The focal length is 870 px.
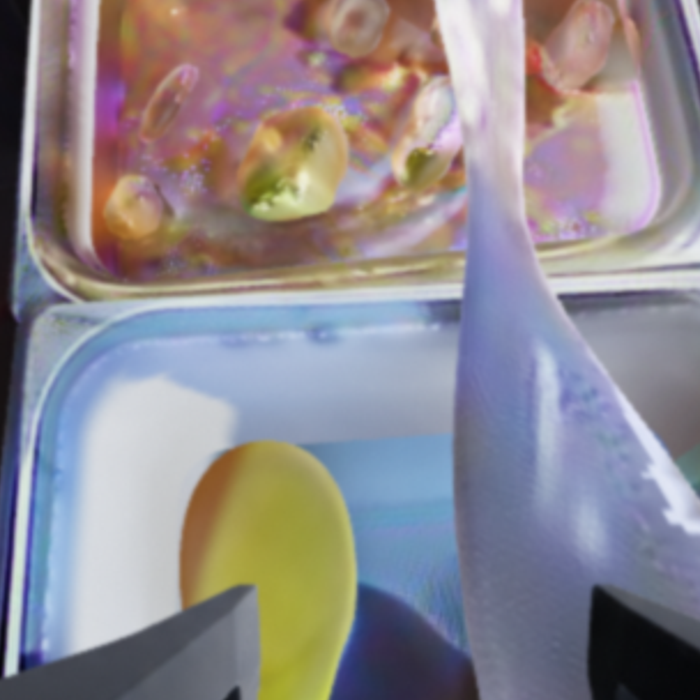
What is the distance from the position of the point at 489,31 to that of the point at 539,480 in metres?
0.11

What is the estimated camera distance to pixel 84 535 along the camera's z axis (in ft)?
0.95

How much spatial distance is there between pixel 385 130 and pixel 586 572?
0.728 feet

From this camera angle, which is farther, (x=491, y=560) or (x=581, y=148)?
(x=581, y=148)

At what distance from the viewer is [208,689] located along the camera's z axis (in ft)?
0.31

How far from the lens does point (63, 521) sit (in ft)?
0.92

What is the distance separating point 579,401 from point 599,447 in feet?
0.04

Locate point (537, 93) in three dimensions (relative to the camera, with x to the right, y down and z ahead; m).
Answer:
(0.076, -0.104, 0.348)

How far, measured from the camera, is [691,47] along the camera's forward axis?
32.3 centimetres

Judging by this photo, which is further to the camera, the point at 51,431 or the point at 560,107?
the point at 560,107

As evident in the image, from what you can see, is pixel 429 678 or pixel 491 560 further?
pixel 429 678

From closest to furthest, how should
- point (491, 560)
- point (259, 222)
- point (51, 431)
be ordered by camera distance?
point (491, 560) → point (51, 431) → point (259, 222)

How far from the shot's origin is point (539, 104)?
1.135ft

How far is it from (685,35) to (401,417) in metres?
0.18

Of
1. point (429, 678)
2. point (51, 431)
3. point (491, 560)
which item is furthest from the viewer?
point (429, 678)

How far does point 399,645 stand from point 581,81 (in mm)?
229

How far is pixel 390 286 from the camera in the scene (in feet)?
0.97

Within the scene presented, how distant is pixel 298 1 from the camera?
37.0 centimetres

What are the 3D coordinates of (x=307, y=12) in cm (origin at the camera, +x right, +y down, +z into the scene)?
(-1.8, -14.3, 36.8)

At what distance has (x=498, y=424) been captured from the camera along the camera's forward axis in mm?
183

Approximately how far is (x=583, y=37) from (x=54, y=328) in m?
0.23

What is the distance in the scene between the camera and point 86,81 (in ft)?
1.16

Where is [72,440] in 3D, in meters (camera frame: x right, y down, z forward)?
(-0.090, 0.029, 0.290)
